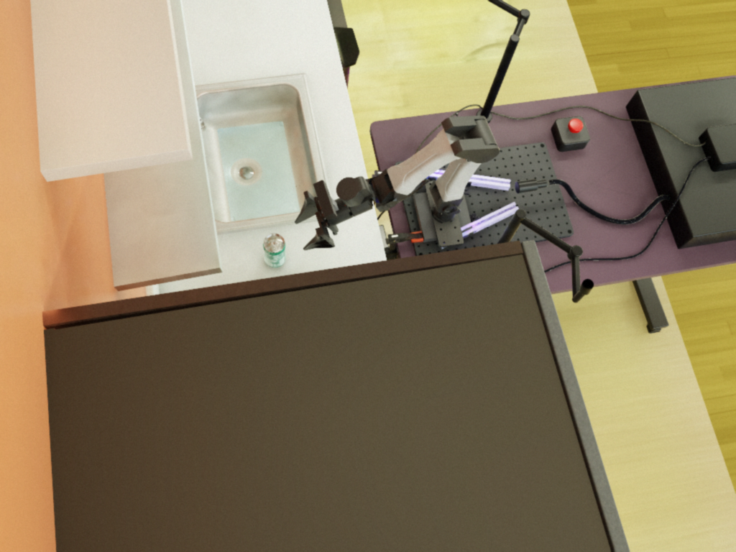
Depth-wise, which is further back, pixel (x=176, y=97) or the green can seen at (x=272, y=255)?
Answer: the green can seen at (x=272, y=255)
Depth-wise, which is further back, pixel (x=579, y=185) or pixel (x=474, y=263)?
Answer: pixel (x=579, y=185)
Depth-wise, which is further back, pixel (x=201, y=353) or pixel (x=614, y=358)?
Answer: pixel (x=614, y=358)
Depth-wise, which is further back, pixel (x=605, y=443) or pixel (x=440, y=100)?
Answer: pixel (x=440, y=100)
So how far is pixel (x=614, y=358) from the green can seen at (x=272, y=255)?
Answer: around 1.60 m
What's the 3D distance pixel (x=201, y=353) to pixel (x=579, y=185)?
Answer: around 1.55 m
Can you estimate how far pixel (x=605, y=443) is from pixel (x=176, y=97)?
Answer: around 2.24 m
